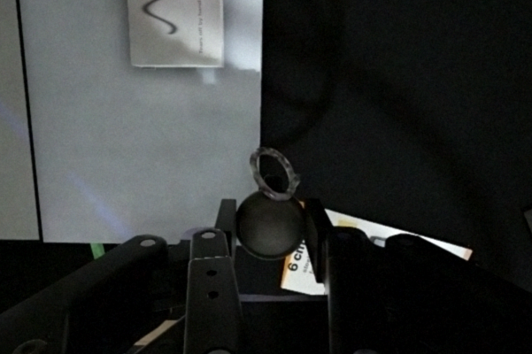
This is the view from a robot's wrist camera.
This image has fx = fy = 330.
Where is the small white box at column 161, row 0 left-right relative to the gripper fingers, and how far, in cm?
5.6 cm left to line up with the small white box at column 161, row 0.
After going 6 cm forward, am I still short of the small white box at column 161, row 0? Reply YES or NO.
NO.
